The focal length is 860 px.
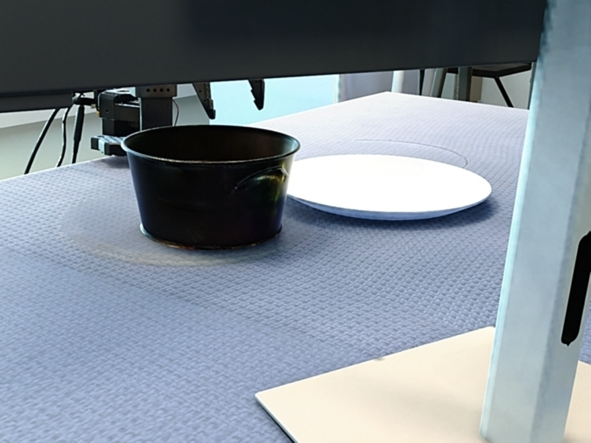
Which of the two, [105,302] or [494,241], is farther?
[494,241]

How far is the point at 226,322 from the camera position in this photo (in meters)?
0.637

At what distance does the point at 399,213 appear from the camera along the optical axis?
2.815 feet

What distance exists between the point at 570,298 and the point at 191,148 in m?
0.536

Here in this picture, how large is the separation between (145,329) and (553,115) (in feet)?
1.112

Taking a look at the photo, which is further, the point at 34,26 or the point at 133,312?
the point at 133,312

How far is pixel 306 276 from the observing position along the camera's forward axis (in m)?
0.733

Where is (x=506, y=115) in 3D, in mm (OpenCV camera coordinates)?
(369, -186, 1508)

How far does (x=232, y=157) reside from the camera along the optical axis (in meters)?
0.909

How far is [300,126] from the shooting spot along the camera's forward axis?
1.359 metres

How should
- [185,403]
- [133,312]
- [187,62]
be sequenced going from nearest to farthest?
[187,62], [185,403], [133,312]

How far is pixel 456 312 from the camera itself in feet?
2.191

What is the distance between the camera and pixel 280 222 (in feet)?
2.746

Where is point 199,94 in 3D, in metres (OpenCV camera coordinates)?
(-0.091, -0.120, 0.813)

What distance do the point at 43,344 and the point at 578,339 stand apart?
1.163 feet

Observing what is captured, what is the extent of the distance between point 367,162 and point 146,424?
0.638 meters

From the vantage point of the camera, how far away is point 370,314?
0.660 meters
